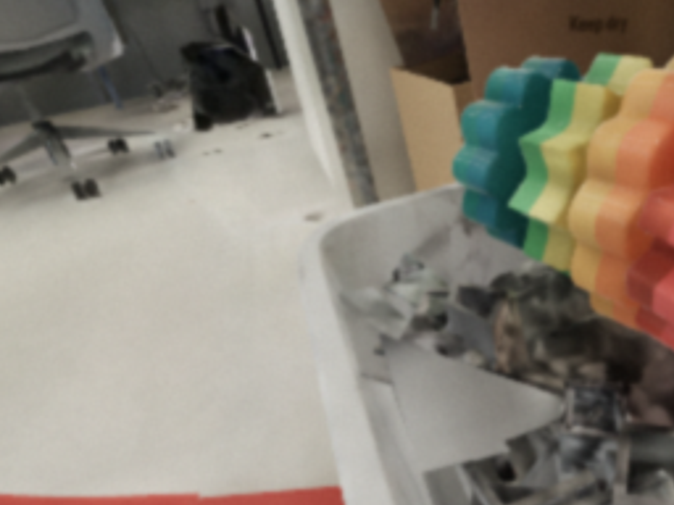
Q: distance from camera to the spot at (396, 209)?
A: Approximately 42.0 cm
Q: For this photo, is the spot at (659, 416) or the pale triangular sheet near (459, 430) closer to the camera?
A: The pale triangular sheet near (459, 430)
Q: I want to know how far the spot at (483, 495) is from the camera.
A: Approximately 16.9 cm
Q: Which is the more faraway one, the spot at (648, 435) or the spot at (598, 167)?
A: The spot at (598, 167)
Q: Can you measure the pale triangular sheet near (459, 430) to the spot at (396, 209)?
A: Approximately 25.0 cm
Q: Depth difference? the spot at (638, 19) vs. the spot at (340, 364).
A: Approximately 50.6 cm
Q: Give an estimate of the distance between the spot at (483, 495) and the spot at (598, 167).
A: Approximately 13.6 cm
